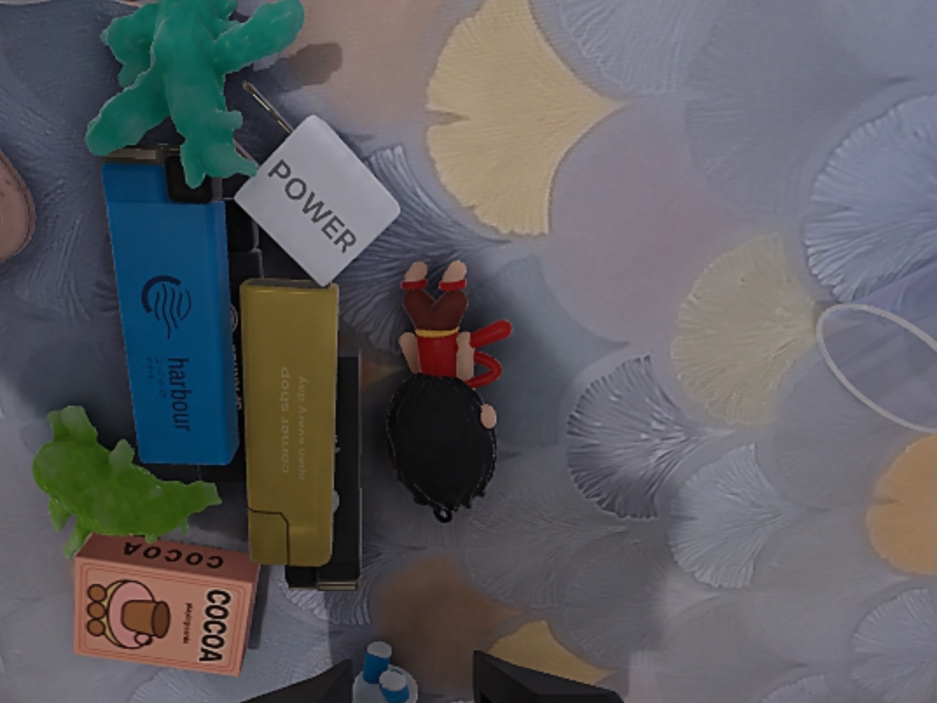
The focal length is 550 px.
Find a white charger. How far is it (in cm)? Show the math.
Pixel: (301, 215)
Endpoints: (251, 218), (335, 134)
Size in the image = sqrt((335 - 251)^2 + (218 - 134)^2) = 119 px
True size: about 2.5 cm
Distance = focal length * true size / size in the image = 550 * 2.5 / 119 = 11.6 cm
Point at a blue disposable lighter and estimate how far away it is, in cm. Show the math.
Pixel: (159, 266)
Endpoints: (157, 143), (197, 464)
Size in the image = sqrt((197 - 157)^2 + (464 - 143)^2) = 323 px
True size: about 7.8 cm
Distance = focal length * true size / size in the image = 550 * 7.8 / 323 = 13.3 cm
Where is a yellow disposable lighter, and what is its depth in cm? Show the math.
Pixel: (280, 366)
Endpoints: (244, 422), (335, 422)
Size in the image = 335 - 244 = 91 px
True size: about 2.3 cm
Distance = focal length * true size / size in the image = 550 * 2.3 / 91 = 13.9 cm
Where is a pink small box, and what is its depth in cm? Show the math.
Pixel: (137, 586)
Endpoints: (75, 591), (251, 615)
Size in the image = sqrt((251 - 75)^2 + (615 - 591)^2) = 178 px
True size: about 5.5 cm
Distance = focal length * true size / size in the image = 550 * 5.5 / 178 = 17.0 cm
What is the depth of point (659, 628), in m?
0.20
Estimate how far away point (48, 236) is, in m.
0.15
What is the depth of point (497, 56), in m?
0.14
